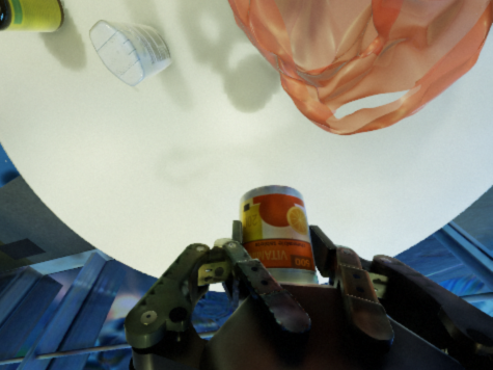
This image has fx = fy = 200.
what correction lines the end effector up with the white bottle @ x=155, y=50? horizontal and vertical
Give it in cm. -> Needs 11.6 cm to the left and 16.2 cm up to point at the white bottle @ x=155, y=50.
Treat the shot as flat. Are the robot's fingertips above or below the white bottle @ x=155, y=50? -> In the shot, the robot's fingertips are below the white bottle @ x=155, y=50.
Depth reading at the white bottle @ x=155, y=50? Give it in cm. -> 20.9 cm or so.
